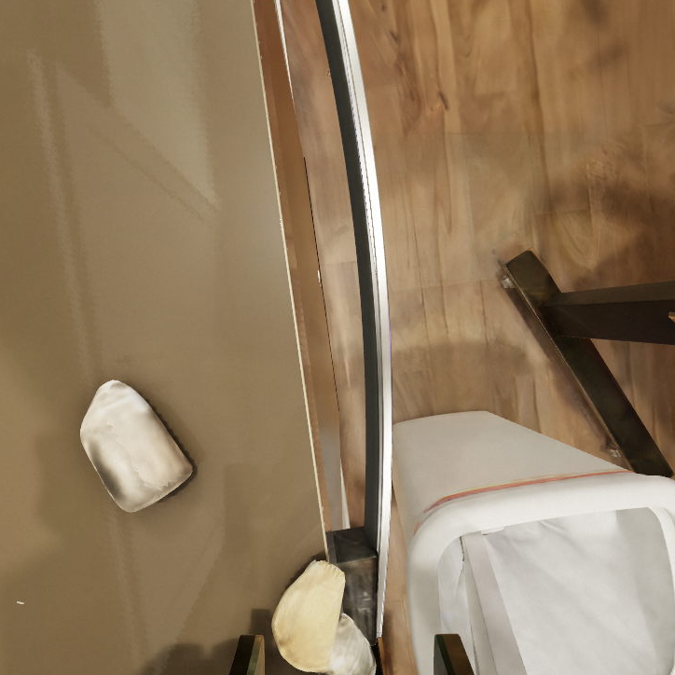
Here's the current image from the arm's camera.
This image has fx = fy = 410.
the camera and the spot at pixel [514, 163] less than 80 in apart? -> Yes
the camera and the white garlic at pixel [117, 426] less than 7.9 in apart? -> Yes
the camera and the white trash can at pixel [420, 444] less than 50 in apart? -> Yes
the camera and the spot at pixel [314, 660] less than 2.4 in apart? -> No
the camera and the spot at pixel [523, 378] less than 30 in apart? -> No
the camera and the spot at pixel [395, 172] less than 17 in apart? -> No
